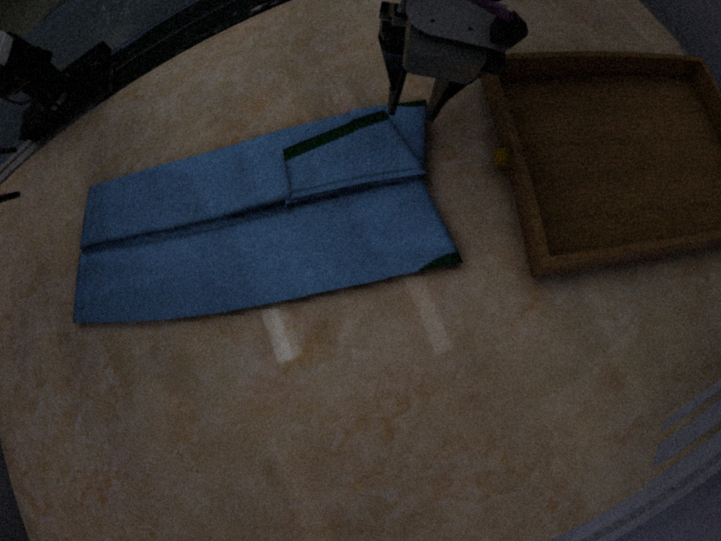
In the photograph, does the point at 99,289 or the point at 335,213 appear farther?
the point at 99,289

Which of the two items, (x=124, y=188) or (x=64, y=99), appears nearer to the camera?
(x=124, y=188)

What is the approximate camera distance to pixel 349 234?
1.204 feet

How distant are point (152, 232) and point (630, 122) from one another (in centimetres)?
53.9

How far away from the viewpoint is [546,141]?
0.361m

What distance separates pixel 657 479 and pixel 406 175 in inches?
14.87

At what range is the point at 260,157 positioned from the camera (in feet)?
1.319

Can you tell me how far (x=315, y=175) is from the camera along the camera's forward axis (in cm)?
37.5

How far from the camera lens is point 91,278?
0.412 m

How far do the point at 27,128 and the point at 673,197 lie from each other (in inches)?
35.71

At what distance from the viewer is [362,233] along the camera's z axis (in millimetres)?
365

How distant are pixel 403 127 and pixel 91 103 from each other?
50.7 cm

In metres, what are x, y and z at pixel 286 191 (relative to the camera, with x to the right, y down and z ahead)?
(-0.072, -0.076, 0.383)

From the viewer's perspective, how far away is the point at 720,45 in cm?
33.2

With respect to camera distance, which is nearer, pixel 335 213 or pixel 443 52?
pixel 443 52

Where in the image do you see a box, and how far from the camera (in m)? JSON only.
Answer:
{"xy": [606, 142], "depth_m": 0.350}

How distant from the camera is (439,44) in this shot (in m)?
0.182

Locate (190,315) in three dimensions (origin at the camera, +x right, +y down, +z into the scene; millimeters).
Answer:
(-169, 45, 378)
